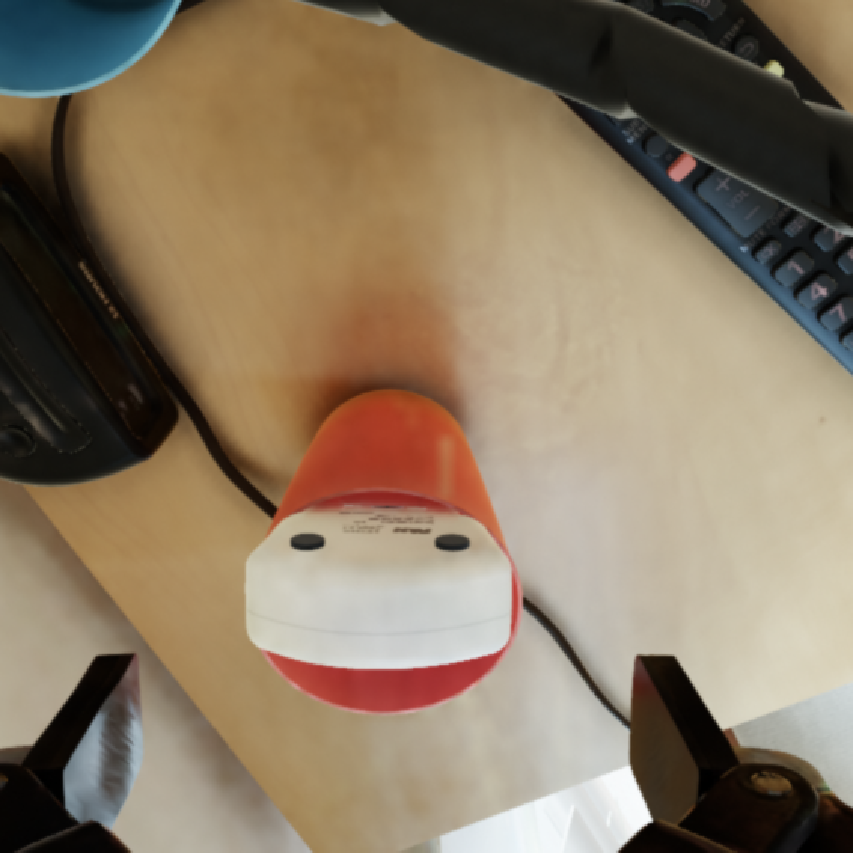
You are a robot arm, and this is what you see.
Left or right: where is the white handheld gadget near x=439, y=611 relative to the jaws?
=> Pretty sure it's right.
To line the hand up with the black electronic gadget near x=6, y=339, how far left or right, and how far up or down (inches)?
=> Correction is 4.3 inches to the left and 1.8 inches up.
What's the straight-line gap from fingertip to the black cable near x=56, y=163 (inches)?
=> That's about 7.5 inches.
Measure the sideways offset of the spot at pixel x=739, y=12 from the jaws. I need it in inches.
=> Roughly 3.7 inches to the right for the spot at pixel x=739, y=12.
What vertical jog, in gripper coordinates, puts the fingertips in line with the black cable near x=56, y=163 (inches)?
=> The gripper's vertical error to the black cable near x=56, y=163, expressed in its own frame, is 3.7 inches up.
